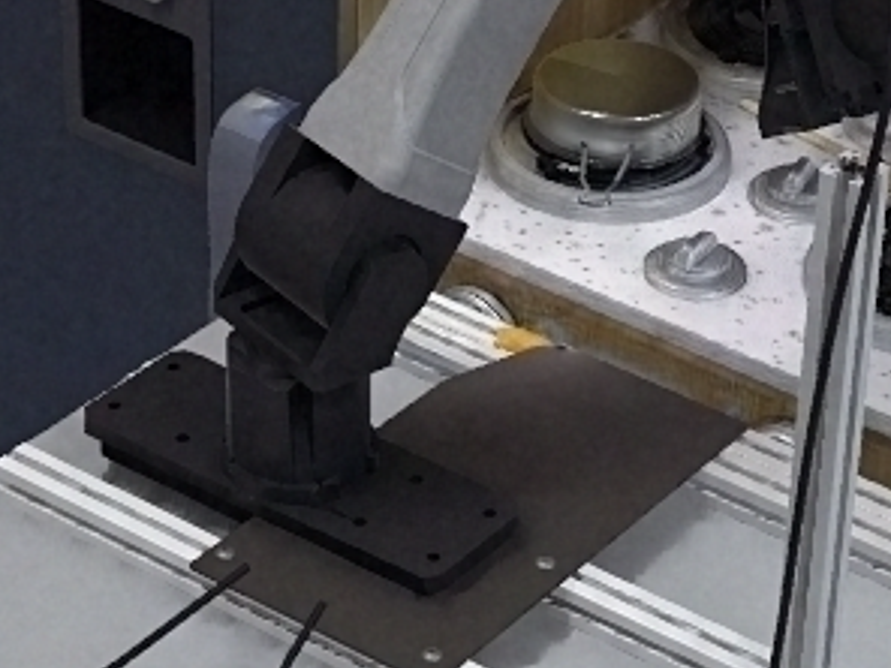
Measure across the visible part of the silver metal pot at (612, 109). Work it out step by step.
Physical size ≈ 9.2 cm
Edges: (546, 150), (686, 60)
Apparent size = √((686 − 546)² + (150 − 60)²) = 166 px
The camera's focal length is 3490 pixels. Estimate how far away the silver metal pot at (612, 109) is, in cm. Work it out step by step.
Distance from the camera = focal length × physical size ÷ apparent size = 3490 × 9.2 ÷ 166 = 193.4 cm
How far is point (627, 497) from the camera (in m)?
1.555
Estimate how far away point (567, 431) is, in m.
1.595
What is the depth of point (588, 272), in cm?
177.2
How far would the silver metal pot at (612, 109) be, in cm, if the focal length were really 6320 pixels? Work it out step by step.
Distance from the camera = focal length × physical size ÷ apparent size = 6320 × 9.2 ÷ 166 = 350.3 cm
